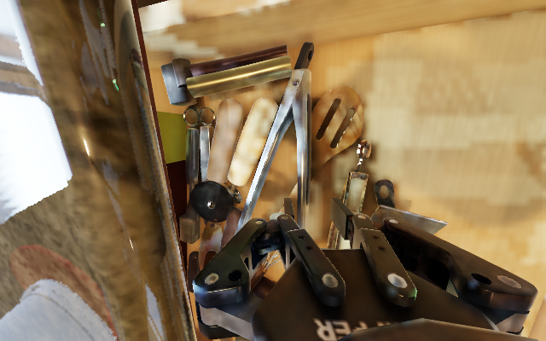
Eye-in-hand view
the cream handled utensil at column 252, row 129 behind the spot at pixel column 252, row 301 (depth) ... 11.9 centimetres.
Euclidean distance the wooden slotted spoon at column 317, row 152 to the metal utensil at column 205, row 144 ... 14.0 centimetres.
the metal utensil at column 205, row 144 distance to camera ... 21.1 centimetres.
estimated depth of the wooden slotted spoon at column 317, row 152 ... 18.2 centimetres.
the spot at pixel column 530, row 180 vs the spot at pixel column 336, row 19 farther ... The spot at pixel column 530, row 180.
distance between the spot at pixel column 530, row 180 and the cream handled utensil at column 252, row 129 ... 27.1 centimetres.
